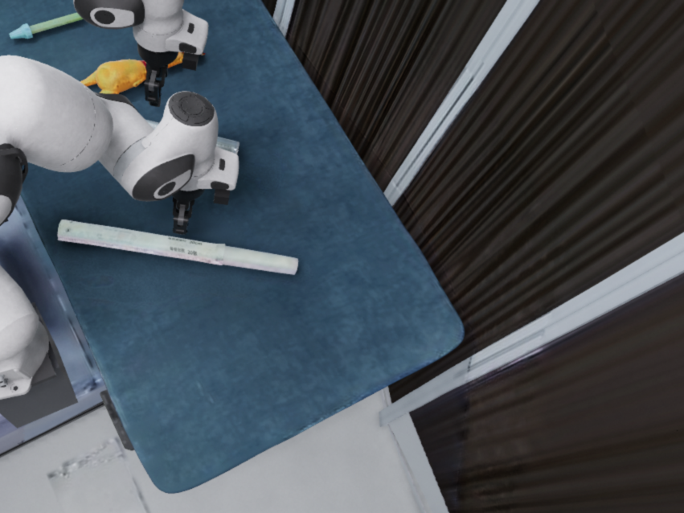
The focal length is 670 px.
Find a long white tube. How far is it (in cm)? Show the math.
Position in the image: (195, 252)
Edges: (57, 229), (298, 266)
Apparent span = sqrt((298 - 57)^2 + (266 - 229)^2) = 244 px
True span: about 48.2 cm
Distance from the camera = focal length * true span / apparent span = 670 * 48.2 / 244 = 132.4 cm
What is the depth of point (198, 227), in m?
1.415
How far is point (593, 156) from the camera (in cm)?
104.0
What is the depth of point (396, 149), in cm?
169.7
